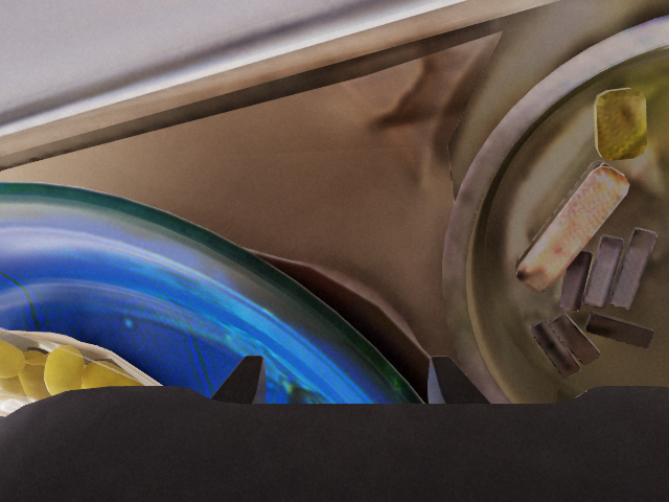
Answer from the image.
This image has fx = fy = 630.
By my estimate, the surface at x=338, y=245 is 309 millimeters from the camera.
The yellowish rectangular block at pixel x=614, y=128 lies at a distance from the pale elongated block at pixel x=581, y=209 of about 34 millimeters.
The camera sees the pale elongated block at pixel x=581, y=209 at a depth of 258 millimeters.
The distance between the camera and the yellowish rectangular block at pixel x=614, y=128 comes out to 250 millimeters.
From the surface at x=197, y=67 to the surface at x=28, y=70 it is 48 millimeters.
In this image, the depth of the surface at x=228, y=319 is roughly 220 millimeters.
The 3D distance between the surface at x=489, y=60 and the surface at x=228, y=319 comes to 157 millimeters.
